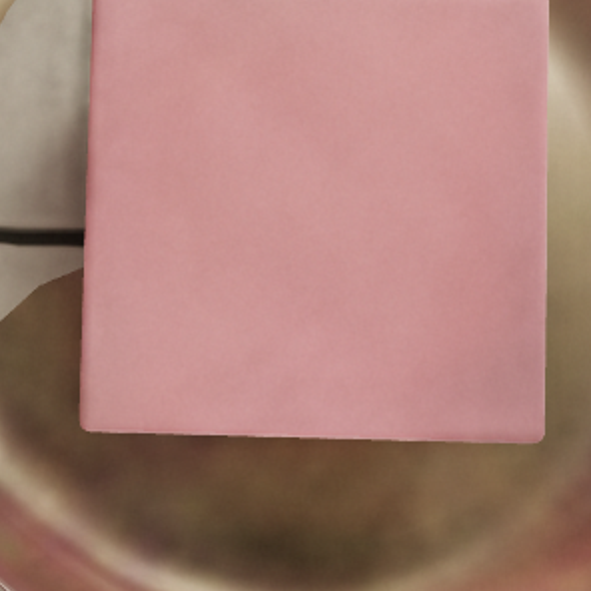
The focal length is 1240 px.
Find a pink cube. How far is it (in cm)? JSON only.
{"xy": [342, 294], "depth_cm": 13.5}
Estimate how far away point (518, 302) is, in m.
0.135
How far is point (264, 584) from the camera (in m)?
0.182
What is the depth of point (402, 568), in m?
0.182
